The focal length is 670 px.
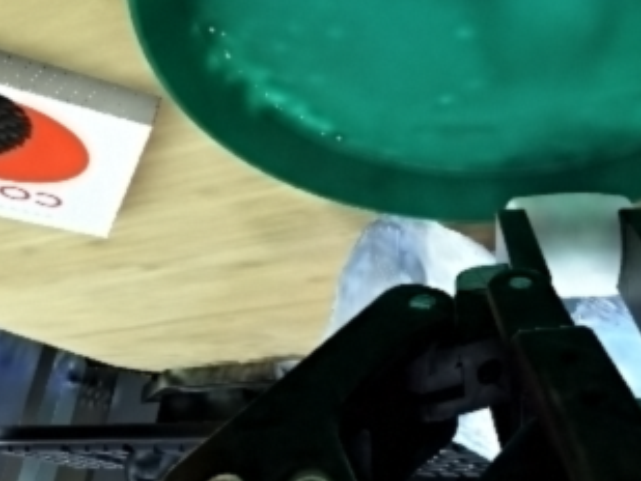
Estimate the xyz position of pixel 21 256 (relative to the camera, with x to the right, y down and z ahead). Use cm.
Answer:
(-14.6, 0.4, 37.4)

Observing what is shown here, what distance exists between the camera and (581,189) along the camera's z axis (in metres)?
0.23

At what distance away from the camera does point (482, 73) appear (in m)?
0.19

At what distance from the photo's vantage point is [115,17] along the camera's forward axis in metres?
0.20

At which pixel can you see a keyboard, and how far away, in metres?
(81, 446), 0.591 metres

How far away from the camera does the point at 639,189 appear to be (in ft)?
0.72

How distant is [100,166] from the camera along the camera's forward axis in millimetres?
254

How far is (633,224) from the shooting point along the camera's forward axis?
0.14 m

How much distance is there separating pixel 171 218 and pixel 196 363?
260mm

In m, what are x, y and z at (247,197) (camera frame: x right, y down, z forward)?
(-0.028, -0.020, 0.294)

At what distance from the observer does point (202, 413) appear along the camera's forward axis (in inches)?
22.24

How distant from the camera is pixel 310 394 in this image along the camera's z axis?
98mm
